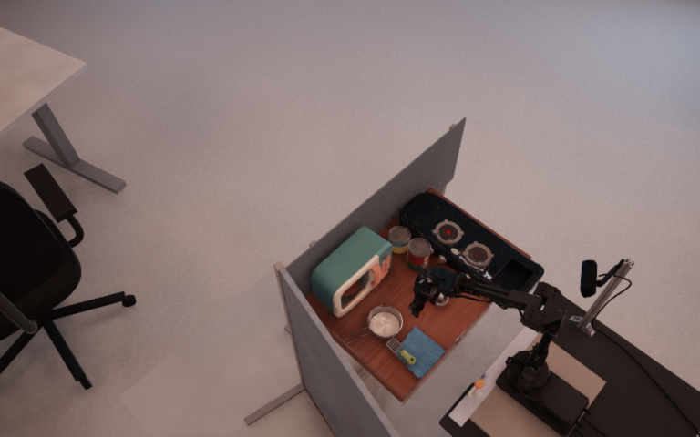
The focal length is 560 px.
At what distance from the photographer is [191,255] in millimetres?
2557

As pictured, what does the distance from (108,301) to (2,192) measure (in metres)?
0.971

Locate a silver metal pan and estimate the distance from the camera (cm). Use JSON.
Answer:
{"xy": [380, 318], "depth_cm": 157.7}

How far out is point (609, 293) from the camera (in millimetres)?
1384

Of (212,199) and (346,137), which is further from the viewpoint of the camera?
(346,137)

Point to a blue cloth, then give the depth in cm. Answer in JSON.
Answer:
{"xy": [425, 346], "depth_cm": 151.8}

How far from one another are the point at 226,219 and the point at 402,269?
4.118ft

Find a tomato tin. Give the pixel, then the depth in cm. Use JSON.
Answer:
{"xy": [421, 248], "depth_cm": 162.7}

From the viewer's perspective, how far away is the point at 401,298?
161.6 cm

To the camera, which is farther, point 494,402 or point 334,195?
point 334,195

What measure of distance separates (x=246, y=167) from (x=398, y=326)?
1566 mm

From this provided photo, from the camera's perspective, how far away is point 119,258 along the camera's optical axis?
2.553 metres

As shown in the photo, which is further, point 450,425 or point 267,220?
point 267,220

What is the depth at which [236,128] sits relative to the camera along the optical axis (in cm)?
302.4

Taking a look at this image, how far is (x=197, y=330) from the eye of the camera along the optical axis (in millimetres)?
2342

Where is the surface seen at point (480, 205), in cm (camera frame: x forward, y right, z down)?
(270.4, 63.0, -6.4)

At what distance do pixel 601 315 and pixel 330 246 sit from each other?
1.404 meters

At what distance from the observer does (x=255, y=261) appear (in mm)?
2533

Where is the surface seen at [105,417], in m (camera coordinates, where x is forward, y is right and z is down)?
(2.136, -0.931, 0.758)

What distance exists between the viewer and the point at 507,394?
1.446m
